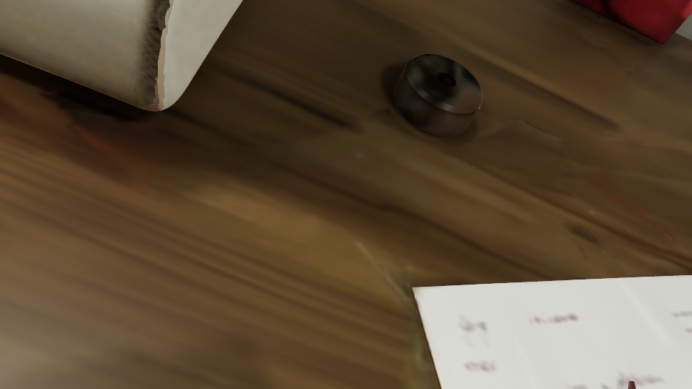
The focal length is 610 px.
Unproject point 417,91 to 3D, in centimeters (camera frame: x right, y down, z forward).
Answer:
(3.2, -4.6, 27.1)

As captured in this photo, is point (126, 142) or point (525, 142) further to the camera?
point (525, 142)

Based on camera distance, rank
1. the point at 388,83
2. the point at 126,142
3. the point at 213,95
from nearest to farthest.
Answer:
the point at 126,142, the point at 213,95, the point at 388,83

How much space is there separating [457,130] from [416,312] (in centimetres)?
10.0

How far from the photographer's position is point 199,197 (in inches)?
8.66

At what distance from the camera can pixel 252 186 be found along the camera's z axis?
231 mm

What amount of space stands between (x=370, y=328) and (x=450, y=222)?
0.065m

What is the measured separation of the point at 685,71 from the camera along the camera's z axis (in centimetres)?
42.0

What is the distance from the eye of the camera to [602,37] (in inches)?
16.17

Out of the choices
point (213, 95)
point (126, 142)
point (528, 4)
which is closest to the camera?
point (126, 142)

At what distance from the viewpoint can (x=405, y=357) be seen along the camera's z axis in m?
0.206

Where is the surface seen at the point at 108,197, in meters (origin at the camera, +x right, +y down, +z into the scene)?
(-0.079, 0.001, 0.208)

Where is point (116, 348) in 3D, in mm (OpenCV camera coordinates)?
(-65, 44, 179)

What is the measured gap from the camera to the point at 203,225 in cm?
21.3

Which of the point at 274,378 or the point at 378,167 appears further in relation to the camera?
the point at 378,167

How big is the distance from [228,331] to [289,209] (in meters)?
0.055

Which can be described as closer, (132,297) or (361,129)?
(132,297)

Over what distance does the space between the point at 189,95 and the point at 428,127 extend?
106 mm

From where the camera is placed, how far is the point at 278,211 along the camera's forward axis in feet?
0.745

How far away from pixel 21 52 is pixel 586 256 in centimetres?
23.1

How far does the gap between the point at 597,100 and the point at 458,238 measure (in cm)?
16.6

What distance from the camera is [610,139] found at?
0.332 metres

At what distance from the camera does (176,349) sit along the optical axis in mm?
184
